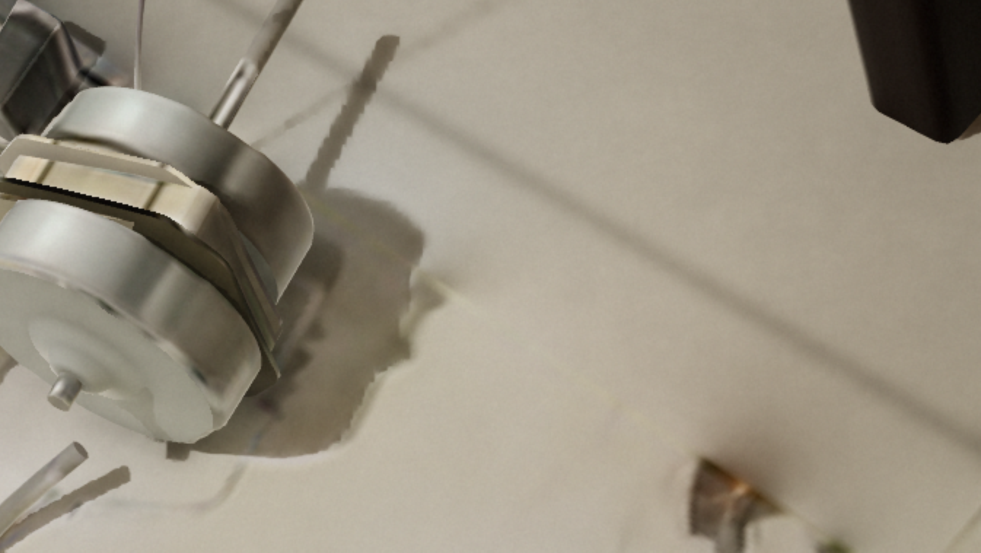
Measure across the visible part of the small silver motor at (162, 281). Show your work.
Actual span: about 11.0 cm
Edge pixels: (95, 87), (215, 430)
Span in the image = sqrt((215 - 95)^2 + (430 - 87)^2) = 363 px
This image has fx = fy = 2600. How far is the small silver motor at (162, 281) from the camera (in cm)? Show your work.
Distance = focal length * actual span / span in the image = 2600 * 11.0 / 363 = 78.8 cm
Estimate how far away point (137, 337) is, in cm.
75.0
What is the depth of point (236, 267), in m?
0.778
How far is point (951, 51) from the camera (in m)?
0.766
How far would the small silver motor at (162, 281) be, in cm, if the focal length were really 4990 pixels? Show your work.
Distance = focal length * actual span / span in the image = 4990 * 11.0 / 363 = 151.2 cm
